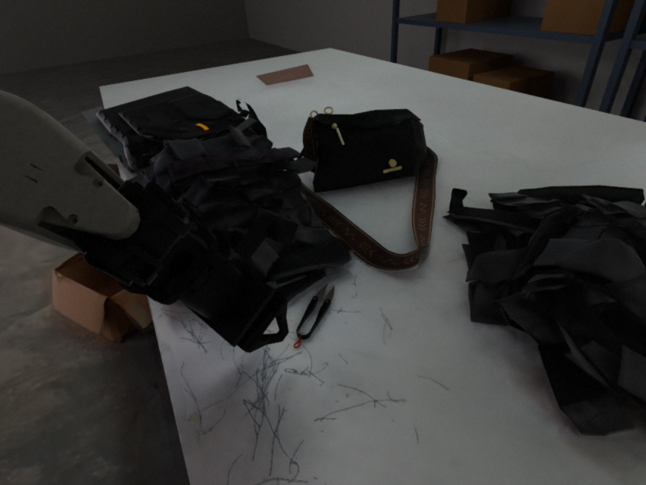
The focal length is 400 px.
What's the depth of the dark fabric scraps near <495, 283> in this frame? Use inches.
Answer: It's roughly 20.1 inches from the lens.
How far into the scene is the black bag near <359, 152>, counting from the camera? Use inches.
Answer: It's about 32.0 inches away.
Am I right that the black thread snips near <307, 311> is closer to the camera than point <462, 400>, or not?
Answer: no
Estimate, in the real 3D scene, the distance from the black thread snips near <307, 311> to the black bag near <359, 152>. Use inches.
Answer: About 15.7 inches.
